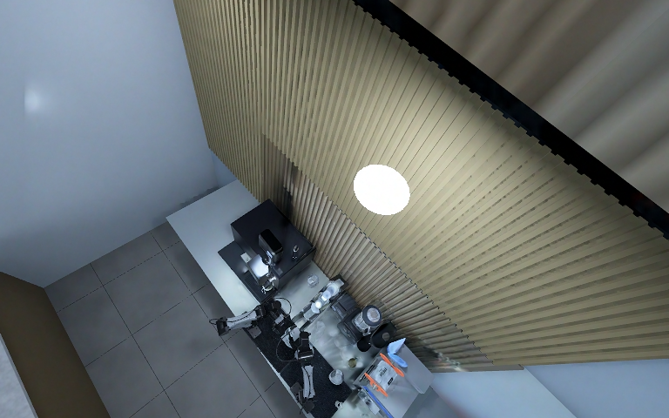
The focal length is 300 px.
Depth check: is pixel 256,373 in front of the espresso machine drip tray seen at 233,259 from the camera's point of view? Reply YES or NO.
NO
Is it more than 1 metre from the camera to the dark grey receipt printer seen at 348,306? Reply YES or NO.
YES
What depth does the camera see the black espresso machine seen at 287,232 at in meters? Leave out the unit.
2.27
